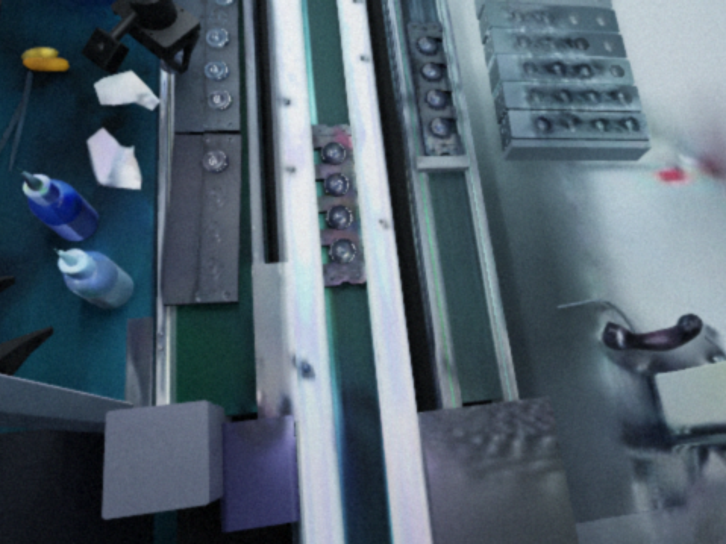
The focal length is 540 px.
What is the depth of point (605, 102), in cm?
114.4
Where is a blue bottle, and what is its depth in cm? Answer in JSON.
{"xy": [108, 293], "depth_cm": 68.8}
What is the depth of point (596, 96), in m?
1.140
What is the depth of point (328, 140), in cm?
85.4
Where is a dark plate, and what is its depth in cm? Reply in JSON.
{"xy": [215, 262], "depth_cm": 76.5}
